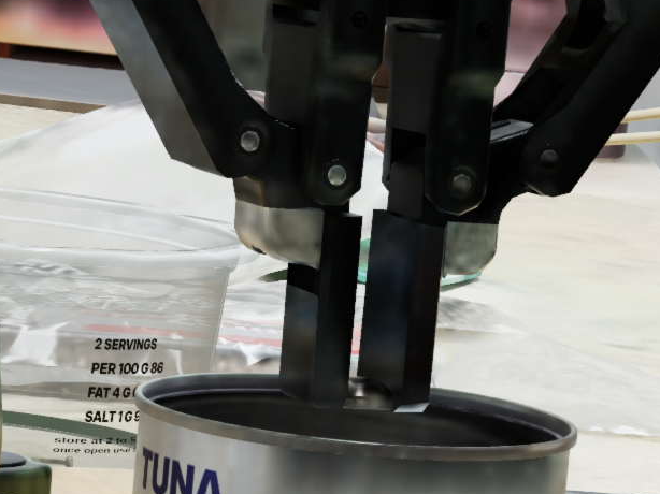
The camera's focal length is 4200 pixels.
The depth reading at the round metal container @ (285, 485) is 77 cm.
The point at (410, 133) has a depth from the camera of 82 cm.
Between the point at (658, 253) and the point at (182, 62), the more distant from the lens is the point at (658, 253).
